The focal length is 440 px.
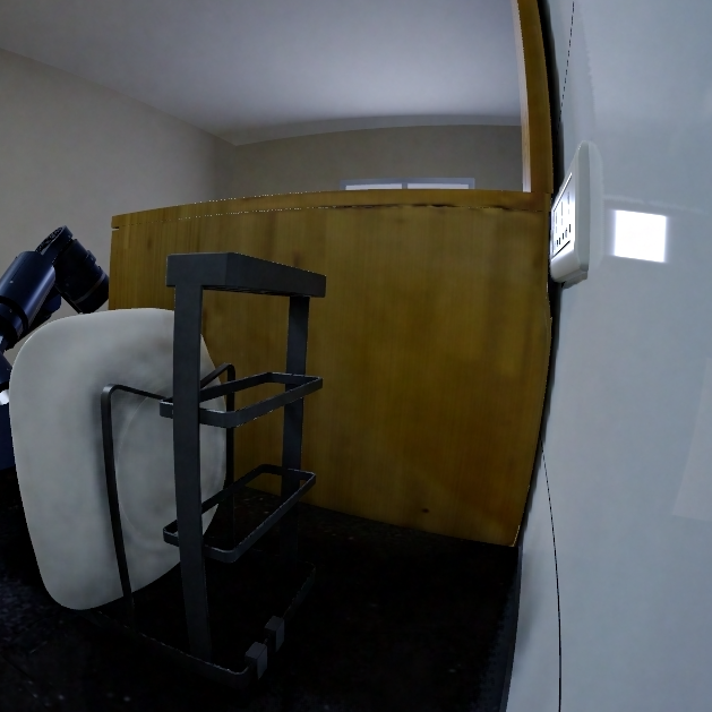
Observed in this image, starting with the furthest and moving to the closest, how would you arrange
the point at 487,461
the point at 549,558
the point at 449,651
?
the point at 487,461 > the point at 449,651 > the point at 549,558

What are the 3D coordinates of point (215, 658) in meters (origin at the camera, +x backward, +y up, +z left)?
(-0.206, -0.176, 0.079)

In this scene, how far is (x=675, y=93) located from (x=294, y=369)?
0.252 metres

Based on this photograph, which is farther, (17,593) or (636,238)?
(17,593)

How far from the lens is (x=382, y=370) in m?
0.398

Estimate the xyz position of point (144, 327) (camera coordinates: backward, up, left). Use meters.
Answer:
(-0.233, 0.017, 0.121)

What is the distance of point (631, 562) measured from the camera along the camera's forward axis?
84 millimetres

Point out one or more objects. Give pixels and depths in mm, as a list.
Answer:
- metal dish rack (199, 273): 166 mm
- white power socket (564, 209): 263 mm

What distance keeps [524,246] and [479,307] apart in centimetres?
6.5

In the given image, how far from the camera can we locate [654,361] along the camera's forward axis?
9.5cm

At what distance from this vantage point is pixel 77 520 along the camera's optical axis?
17.7 centimetres

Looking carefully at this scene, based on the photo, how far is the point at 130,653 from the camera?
19.3 cm

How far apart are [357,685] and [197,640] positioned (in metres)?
0.091

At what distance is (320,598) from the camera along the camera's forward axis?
27.9cm

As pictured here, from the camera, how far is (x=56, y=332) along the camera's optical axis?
0.188 metres

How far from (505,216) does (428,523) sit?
28.5 centimetres

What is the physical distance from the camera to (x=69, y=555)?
17.7cm

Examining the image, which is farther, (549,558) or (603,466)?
(549,558)
